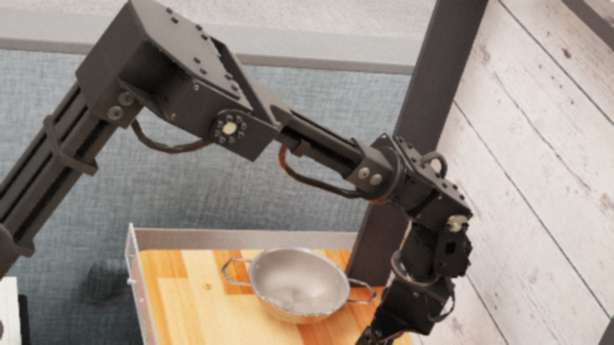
### Is the camera more than 68 cm away from the wok at (309, 285)?
yes

### Tell me the distance from the viewpoint to the spot at (142, 16). Reply in plain English.
The spot at (142, 16) sits 56.3 cm from the camera.

### which one is more distant the spot at (124, 322) or the spot at (517, 120)
Reply in plain English.
Between the spot at (124, 322) and the spot at (517, 120), the one lying at greater depth is the spot at (124, 322).

### Please report the distance between the lens and the spot at (86, 215). Reply in plain English.
From the lens, the spot at (86, 215) is about 95.9 cm away.

### quick check: the spot at (440, 186) or the spot at (585, 14) closer to cam? Reply in plain English.
Between the spot at (440, 186) and the spot at (585, 14), the one closer to the camera is the spot at (585, 14).

### what depth is the spot at (521, 326) at
Reply in plain English.
The camera's distance to the spot at (521, 326) comes out to 76.7 cm.

